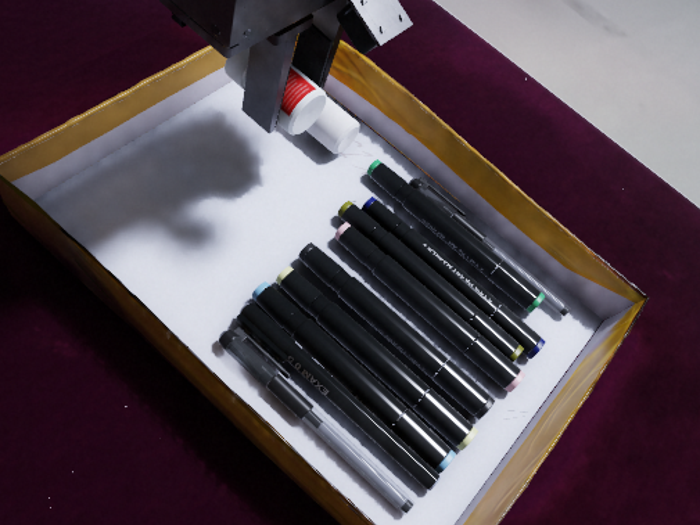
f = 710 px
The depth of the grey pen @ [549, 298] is 0.475 metres.
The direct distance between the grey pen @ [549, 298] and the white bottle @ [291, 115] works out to 0.210 metres.
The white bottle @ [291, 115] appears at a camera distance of 0.419 metres.
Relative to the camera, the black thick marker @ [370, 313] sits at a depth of 0.432 metres.
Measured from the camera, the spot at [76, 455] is 0.368 metres away.
